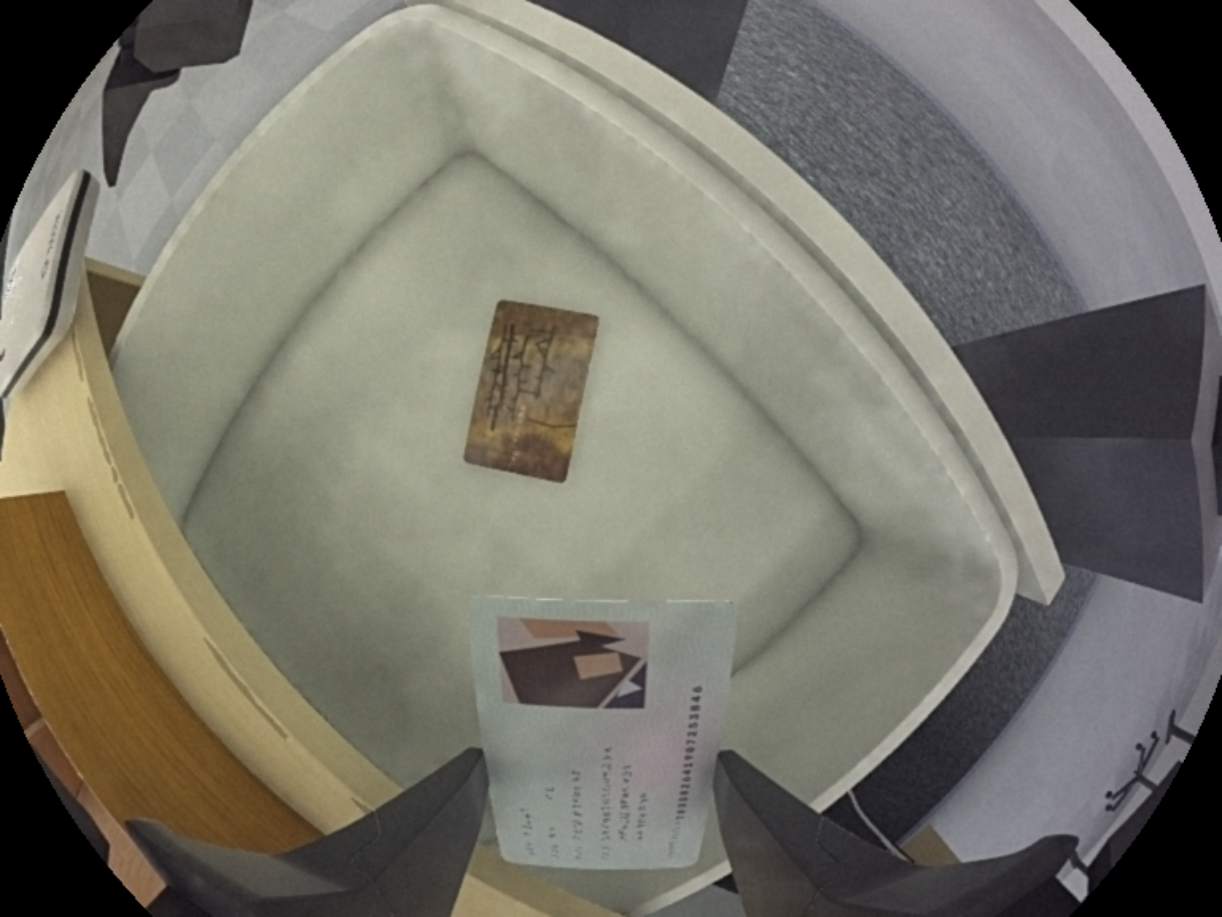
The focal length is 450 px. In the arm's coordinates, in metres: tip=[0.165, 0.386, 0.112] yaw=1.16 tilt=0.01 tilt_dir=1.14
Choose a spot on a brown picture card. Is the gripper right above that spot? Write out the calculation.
Brown picture card: pixel (541, 363)
Where the gripper would land: (603, 591)
Gap right in the image ≈ -0.031 m
Gap up in the image ≈ 0.115 m
Image right, in the arm's axes = (cos(yaw), sin(yaw)) = (cos(1.16), sin(1.16)) = (0.399, 0.917)
Image up, in the arm's axes = (-sin(yaw), cos(yaw)) = (-0.917, 0.399)
Move = gap right × image right + gap up × image up = -0.031 × (0.399, 0.917) + 0.115 × (-0.917, 0.399) = (-0.118, 0.017) m
Target = tip + move = (0.165, 0.386) + (-0.118, 0.017) = (0.047, 0.403) m
Distance to move = √((-0.118)² + 0.017²) = 0.119 m
Lined up (within 0.02 m)? 0.119 ≥ 0.02, so no
